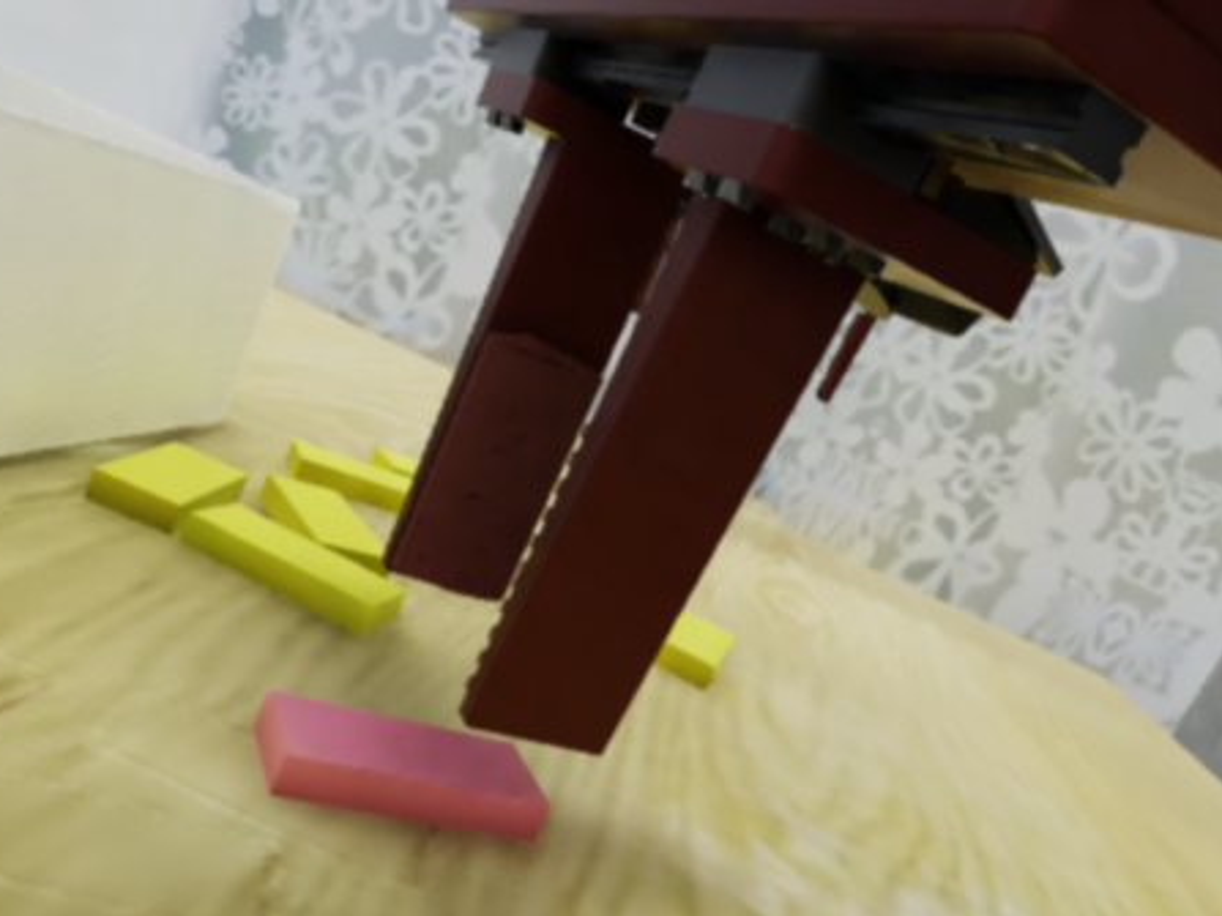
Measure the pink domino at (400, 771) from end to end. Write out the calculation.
Actual span ~ 4.8 cm
Endpoints: (257, 739), (551, 805)
Span in pixels = sqrt((551 - 257)**2 + (805 - 739)**2) = 301 px
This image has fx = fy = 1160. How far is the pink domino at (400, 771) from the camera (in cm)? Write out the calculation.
Depth = focal length * actual span / span in pixels = 1160 * 4.8 / 301 = 18.5 cm
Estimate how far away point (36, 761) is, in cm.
15.3
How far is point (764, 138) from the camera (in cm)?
11.2
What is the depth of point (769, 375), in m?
0.143
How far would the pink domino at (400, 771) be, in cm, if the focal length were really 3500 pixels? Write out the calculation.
Depth = focal length * actual span / span in pixels = 3500 * 4.8 / 301 = 55.8 cm
